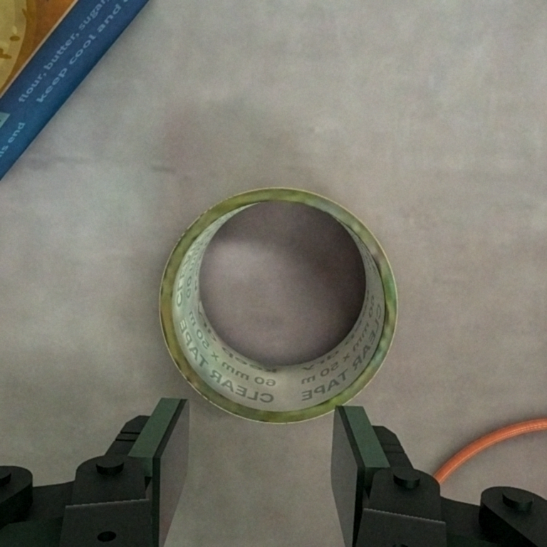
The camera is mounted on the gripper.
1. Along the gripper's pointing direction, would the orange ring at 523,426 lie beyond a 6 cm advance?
Yes
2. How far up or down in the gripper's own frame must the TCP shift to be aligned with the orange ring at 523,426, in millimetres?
43 down
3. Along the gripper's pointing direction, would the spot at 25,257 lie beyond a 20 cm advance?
No
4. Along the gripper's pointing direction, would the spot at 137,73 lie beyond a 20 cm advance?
No
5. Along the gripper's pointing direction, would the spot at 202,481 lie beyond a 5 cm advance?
Yes
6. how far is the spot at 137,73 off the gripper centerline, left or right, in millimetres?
56 to the left
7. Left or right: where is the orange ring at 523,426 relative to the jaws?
right
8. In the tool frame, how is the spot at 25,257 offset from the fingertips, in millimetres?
110 to the left / 32 up / 130 forward
